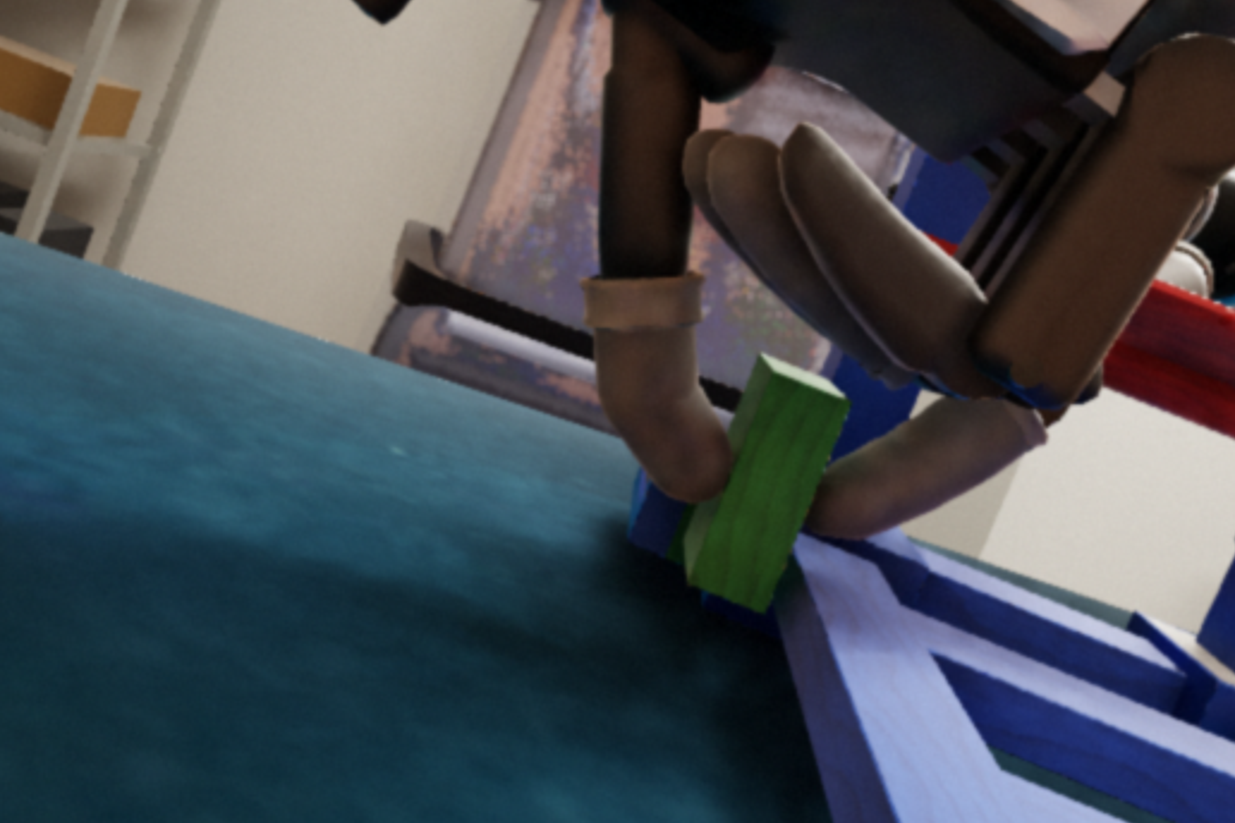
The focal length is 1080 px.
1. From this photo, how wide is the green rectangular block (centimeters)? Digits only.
1.6
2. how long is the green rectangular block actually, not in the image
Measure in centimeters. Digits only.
4.6
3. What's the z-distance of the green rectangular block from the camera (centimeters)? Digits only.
20.5
